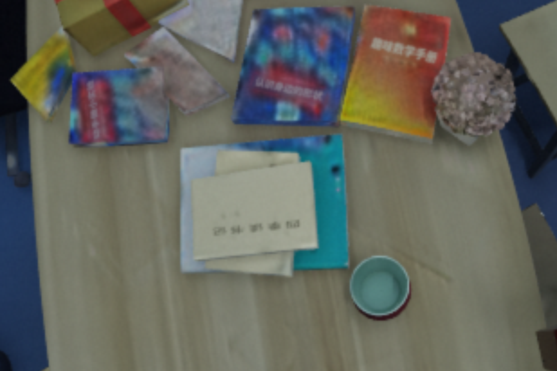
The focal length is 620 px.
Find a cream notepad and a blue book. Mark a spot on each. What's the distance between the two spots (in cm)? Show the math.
Cream notepad: pixel (260, 213), depth ≈ 89.4 cm
Blue book: pixel (285, 63), depth ≈ 96.7 cm
Difference in the image plane ≈ 24.4 cm
Depth difference = 96.7 − 89.4 = 7.3 cm
Total distance = √(difference in the image plane² + depth difference²) = √(24.4² + 7.3²) = 25.5 cm
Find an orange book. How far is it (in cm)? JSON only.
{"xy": [415, 51], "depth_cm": 91.2}
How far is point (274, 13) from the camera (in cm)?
99.2
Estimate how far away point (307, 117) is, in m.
0.939
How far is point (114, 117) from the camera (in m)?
1.033
